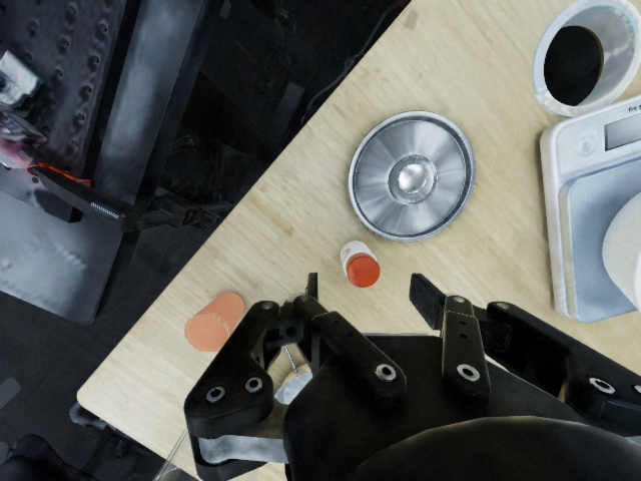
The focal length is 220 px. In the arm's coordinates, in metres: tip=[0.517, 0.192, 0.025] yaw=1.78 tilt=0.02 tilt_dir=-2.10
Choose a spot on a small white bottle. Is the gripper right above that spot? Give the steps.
Small white bottle: pixel (351, 250)
Going straight down, the gripper lands at: (358, 273)
Error right in the image ≈ -0.004 m
Error up in the image ≈ 0.013 m
Image right, in the arm's axes = (cos(yaw), sin(yaw)) = (cos(1.78), sin(1.78)) = (-0.208, 0.978)
Image up, in the arm's axes = (-sin(yaw), cos(yaw)) = (-0.978, -0.208)
Move = error right * image right + error up * image up = -0.004 * (-0.208, 0.978) + 0.013 * (-0.978, -0.208) = (-0.012, -0.007) m
New position = tip + move = (0.517, 0.192) + (-0.012, -0.007) = (0.505, 0.185) m
Length of the move = sqrt((-0.012)^2 + (-0.007)^2) = 0.014 m
Lined up (within 0.02 m)? 0.014 < 0.02, so yes
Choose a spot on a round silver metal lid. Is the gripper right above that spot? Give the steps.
Round silver metal lid: pixel (407, 187)
Going straight down, the gripper lands at: (358, 273)
Error right in the image ≈ 0.048 m
Error up in the image ≈ 0.070 m
Image right, in the arm's axes = (cos(yaw), sin(yaw)) = (cos(1.78), sin(1.78)) = (-0.208, 0.978)
Image up, in the arm's axes = (-sin(yaw), cos(yaw)) = (-0.978, -0.208)
Move = error right * image right + error up * image up = 0.048 * (-0.208, 0.978) + 0.070 * (-0.978, -0.208) = (-0.078, 0.032) m
New position = tip + move = (0.517, 0.192) + (-0.078, 0.032) = (0.439, 0.224) m
Length of the move = sqrt((-0.078)^2 + 0.032^2) = 0.084 m
Lined up (within 0.02 m)? 0.084 >= 0.02, so no
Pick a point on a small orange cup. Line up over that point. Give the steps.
Small orange cup: pixel (205, 322)
Going straight down, the gripper lands at: (358, 273)
Error right in the image ≈ -0.151 m
Error up in the image ≈ -0.066 m
Image right, in the arm's axes = (cos(yaw), sin(yaw)) = (cos(1.78), sin(1.78)) = (-0.208, 0.978)
Image up, in the arm's axes = (-sin(yaw), cos(yaw)) = (-0.978, -0.208)
Move = error right * image right + error up * image up = -0.151 * (-0.208, 0.978) + (-0.066) * (-0.978, -0.208) = (0.096, -0.134) m
New position = tip + move = (0.517, 0.192) + (0.096, -0.134) = (0.613, 0.058) m
Length of the move = sqrt(0.096^2 + (-0.134)^2) = 0.165 m
Lined up to begin with (within 0.02 m)? 0.165 >= 0.02, so no
